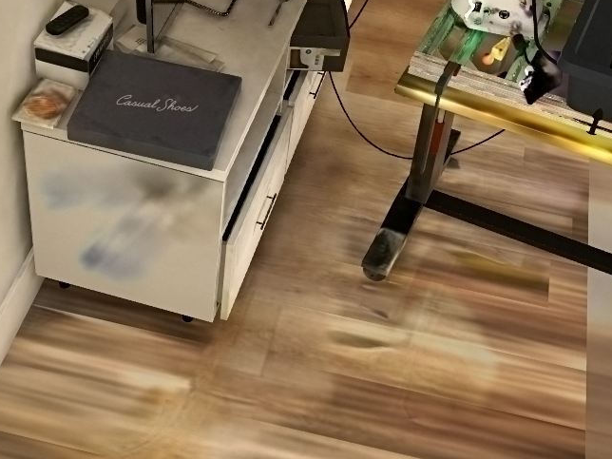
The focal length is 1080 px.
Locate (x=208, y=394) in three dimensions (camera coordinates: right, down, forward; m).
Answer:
(-0.229, 0.389, 2.572)

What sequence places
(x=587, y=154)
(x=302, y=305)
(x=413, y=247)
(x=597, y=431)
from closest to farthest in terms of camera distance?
1. (x=587, y=154)
2. (x=597, y=431)
3. (x=302, y=305)
4. (x=413, y=247)

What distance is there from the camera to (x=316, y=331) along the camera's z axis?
2.737m

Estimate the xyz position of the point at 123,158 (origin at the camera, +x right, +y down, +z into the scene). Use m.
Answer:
(-0.382, -0.149, 2.261)

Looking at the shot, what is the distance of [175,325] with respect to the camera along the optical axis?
2.703 meters

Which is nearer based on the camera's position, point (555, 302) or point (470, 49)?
point (470, 49)

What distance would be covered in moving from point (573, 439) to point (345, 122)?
1.207m

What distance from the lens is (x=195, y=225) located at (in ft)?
7.714

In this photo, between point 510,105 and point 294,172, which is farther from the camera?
point 294,172

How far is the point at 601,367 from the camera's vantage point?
2753 millimetres

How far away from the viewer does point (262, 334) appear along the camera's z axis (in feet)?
8.894

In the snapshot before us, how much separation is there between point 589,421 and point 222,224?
102.3cm

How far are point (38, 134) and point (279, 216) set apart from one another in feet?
2.922

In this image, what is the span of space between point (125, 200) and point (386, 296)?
2.658 ft

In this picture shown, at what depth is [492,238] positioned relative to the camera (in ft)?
9.940

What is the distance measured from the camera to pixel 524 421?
8.577ft

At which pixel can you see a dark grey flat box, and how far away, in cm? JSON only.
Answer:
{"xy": [196, 104], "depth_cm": 229.2}

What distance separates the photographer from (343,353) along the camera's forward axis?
106.24 inches
